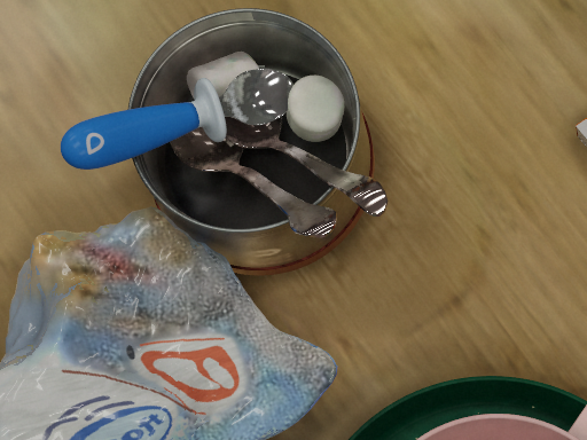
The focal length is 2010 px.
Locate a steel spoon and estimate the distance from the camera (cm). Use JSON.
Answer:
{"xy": [369, 191], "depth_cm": 92.3}

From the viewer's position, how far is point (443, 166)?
1.041m

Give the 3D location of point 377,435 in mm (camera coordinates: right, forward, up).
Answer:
(42, 1001, -107)

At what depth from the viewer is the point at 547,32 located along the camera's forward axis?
1.053 m

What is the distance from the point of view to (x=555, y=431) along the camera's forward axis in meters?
0.908

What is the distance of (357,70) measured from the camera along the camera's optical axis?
1.059 meters

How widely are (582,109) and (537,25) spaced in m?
0.052

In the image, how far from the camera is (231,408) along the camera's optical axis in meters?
0.952

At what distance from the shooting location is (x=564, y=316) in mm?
1015

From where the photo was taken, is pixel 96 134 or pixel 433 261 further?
pixel 433 261

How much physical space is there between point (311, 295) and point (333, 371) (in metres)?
0.081

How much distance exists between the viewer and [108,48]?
3.530 ft

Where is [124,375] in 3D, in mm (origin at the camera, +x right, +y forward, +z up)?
(-80, 950, -73)

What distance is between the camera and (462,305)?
40.21 inches

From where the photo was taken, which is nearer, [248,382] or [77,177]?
[248,382]

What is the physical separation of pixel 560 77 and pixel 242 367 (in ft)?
0.772

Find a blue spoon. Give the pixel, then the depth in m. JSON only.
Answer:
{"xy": [247, 89], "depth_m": 1.001}

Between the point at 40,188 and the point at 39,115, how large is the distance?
41 mm

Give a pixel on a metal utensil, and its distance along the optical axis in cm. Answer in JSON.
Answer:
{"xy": [213, 157], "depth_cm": 101.8}

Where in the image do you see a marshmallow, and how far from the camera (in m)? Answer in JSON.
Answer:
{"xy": [315, 103], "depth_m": 0.996}
